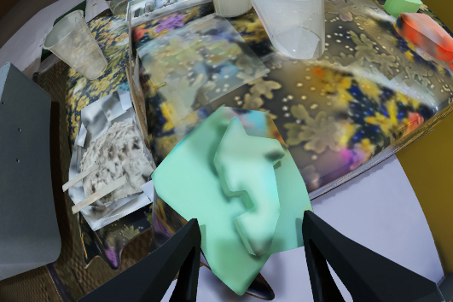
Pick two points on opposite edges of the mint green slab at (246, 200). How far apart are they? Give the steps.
True size ~ 9.9 cm
Opposite edges: (195, 128), (282, 251)
Size in pixels = sqrt((282 - 195)**2 + (251 - 128)**2) = 151 px
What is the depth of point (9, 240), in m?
0.221
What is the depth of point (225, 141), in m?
0.132
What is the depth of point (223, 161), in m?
0.129
